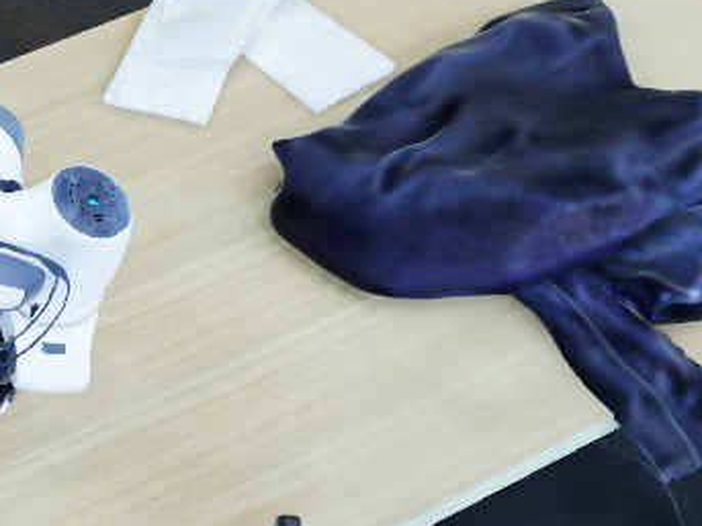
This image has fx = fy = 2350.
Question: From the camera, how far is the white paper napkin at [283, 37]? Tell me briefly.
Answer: That's 2.62 meters.

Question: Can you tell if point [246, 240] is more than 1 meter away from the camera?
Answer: yes

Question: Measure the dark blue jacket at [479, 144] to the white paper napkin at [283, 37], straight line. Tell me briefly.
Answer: Estimated: 0.31 meters.

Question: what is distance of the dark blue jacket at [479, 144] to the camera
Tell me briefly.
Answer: The camera is 2.43 meters from the dark blue jacket at [479, 144].

